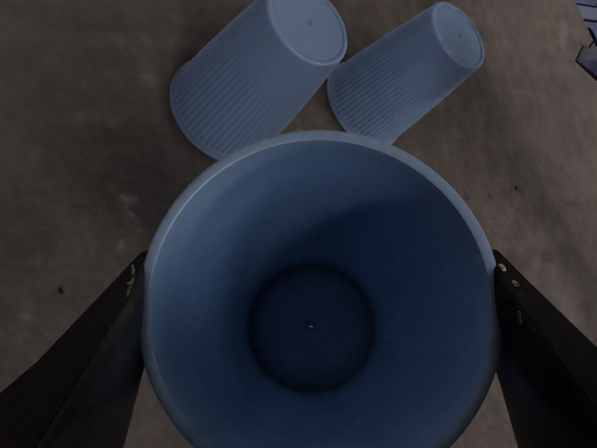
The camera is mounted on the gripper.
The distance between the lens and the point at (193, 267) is 5.9 inches.
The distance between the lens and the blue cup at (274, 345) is 8.7 inches.
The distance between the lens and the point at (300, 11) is 12.0 inches.
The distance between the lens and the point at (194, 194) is 5.1 inches.
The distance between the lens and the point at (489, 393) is 17.7 inches.
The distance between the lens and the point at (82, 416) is 3.9 inches.
